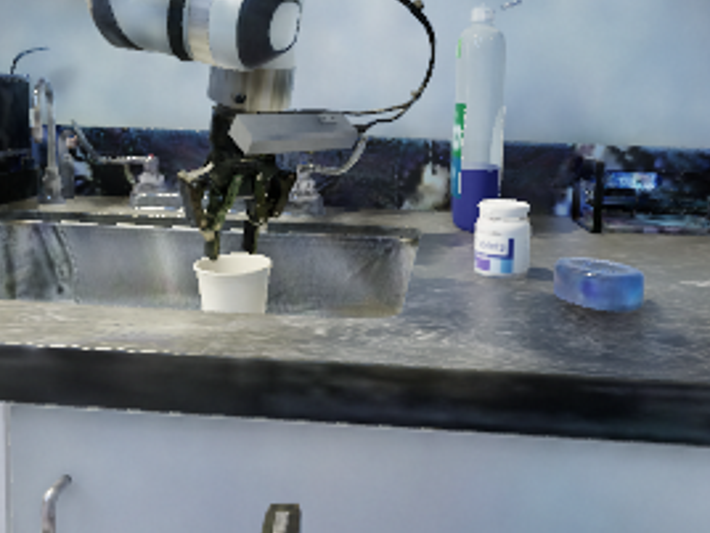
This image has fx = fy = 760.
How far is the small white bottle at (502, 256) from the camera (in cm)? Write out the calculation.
Physical size ≈ 5.0 cm
Endpoints: (502, 220), (502, 278)
Size in the image = 278 - 220 = 58 px
Depth = focal length × physical size / size in the image = 760 × 5.0 / 58 = 65.5 cm
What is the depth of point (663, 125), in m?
1.04
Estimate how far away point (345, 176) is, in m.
1.06
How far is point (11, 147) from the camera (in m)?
1.01
